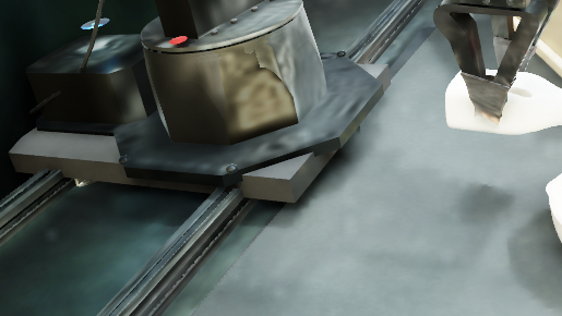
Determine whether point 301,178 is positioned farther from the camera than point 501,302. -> yep
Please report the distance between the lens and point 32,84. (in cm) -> 64.2 cm
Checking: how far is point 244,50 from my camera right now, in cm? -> 52.0 cm
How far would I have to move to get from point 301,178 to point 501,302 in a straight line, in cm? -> 16.0 cm
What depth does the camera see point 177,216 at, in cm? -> 54.2 cm
